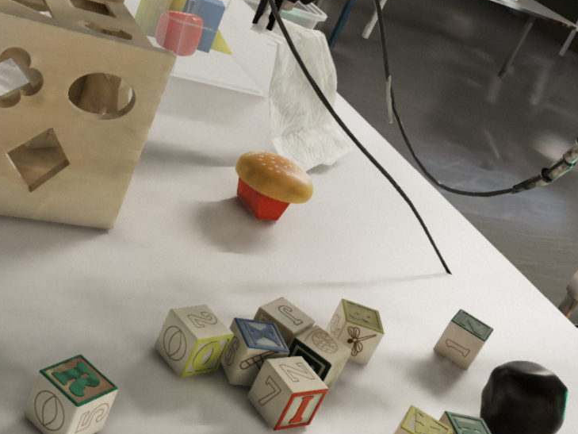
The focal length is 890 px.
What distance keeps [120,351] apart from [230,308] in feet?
0.366

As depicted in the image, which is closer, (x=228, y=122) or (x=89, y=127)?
(x=89, y=127)

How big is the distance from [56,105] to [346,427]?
279 millimetres

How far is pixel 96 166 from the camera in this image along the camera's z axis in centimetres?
61.5

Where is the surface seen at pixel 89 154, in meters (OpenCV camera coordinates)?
(-0.137, -0.043, 0.608)

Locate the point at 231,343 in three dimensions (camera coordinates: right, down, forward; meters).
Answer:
(-0.036, 0.079, 0.555)

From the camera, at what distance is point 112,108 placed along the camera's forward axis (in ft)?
2.165

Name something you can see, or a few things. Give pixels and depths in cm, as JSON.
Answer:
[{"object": "pale letter block", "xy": [283, 401], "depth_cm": 52.0}, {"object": "wooden shape sorter box", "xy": [81, 173], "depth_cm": 61.3}]

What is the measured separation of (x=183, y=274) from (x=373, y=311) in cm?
13.9

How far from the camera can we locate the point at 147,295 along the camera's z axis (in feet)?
1.958

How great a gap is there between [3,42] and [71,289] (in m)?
0.160

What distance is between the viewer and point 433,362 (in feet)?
2.226

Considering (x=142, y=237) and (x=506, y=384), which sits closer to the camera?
(x=506, y=384)

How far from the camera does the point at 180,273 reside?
639mm

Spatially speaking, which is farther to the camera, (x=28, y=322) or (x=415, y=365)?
(x=415, y=365)

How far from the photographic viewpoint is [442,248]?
0.883 m

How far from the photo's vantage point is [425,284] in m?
0.794

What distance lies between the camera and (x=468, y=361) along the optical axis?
682 mm
